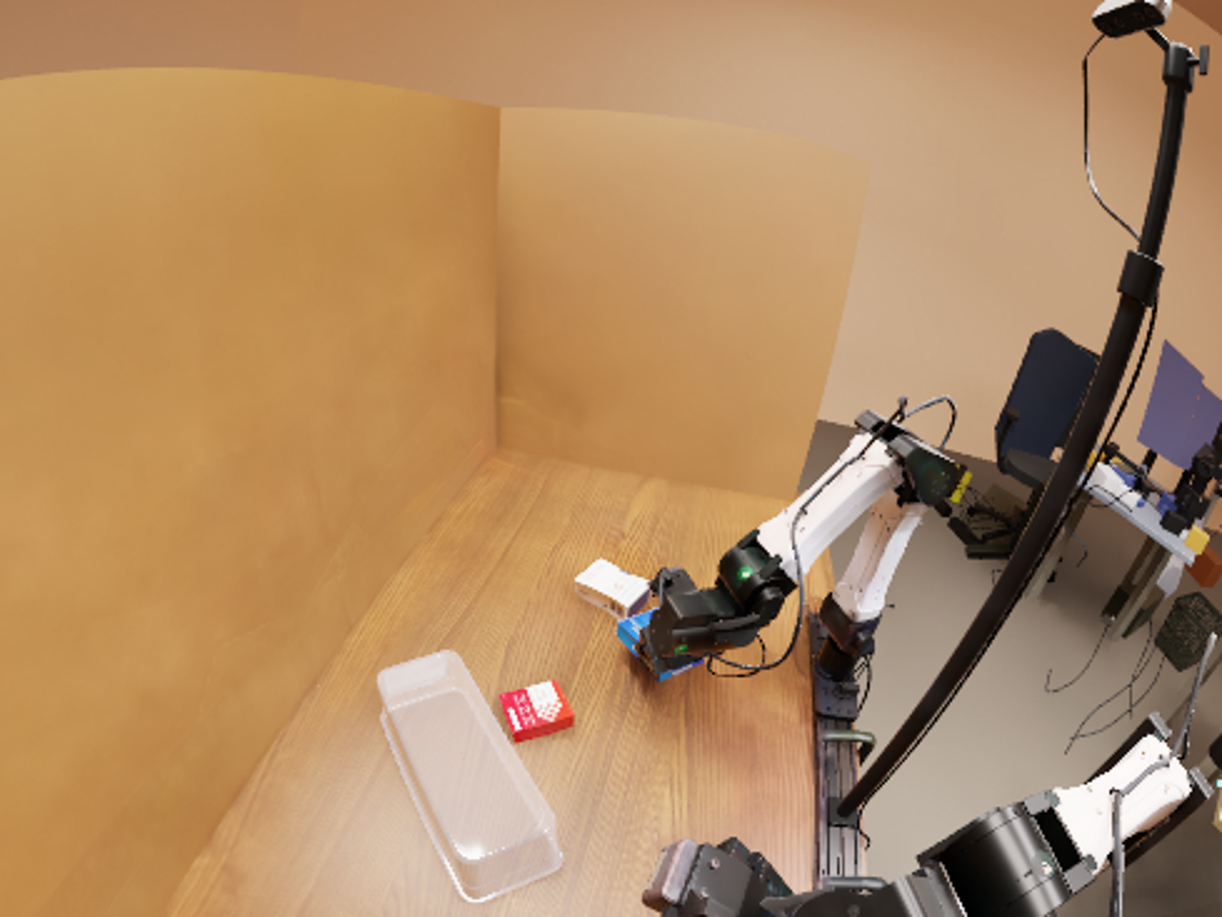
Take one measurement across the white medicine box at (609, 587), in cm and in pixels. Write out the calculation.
Actual size ≈ 11.8 cm
Edges: (582, 574), (644, 605)
Size in the image = √((644 - 582)² + (605 - 574)²) = 69 px
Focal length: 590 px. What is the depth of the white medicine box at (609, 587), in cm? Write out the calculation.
Depth = focal length × actual size / size in the image = 590 × 11.8 / 69 = 100.9 cm
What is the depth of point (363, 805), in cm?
63.9
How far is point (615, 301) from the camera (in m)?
1.17
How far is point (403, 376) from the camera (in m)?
0.92
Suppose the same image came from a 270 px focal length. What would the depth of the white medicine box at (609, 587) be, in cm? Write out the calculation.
Depth = focal length × actual size / size in the image = 270 × 11.8 / 69 = 46.2 cm
